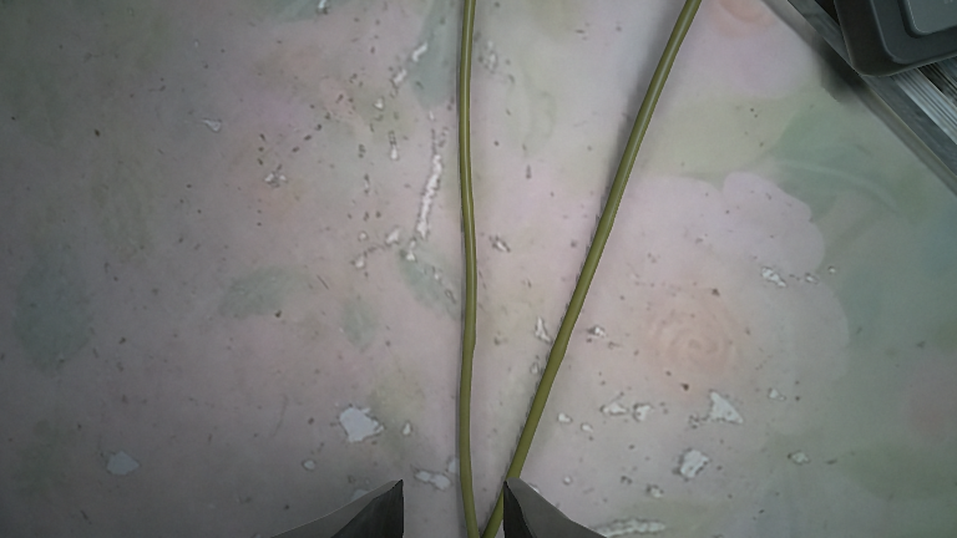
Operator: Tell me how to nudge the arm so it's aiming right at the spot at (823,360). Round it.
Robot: To point right at the spot at (823,360), I need to shift 6 in to the right and 1 in up.
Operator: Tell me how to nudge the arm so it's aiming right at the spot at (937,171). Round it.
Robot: To point right at the spot at (937,171), I need to shift 7 in to the right and 4 in up.
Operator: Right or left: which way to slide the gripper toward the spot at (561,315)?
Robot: In this image, the spot at (561,315) sits on the gripper's right.
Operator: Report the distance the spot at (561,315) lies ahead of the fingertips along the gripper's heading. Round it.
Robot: Only counting the approach direction, the spot at (561,315) is forward of the fingertip plane by 2 in.
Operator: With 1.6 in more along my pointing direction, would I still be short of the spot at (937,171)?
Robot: yes
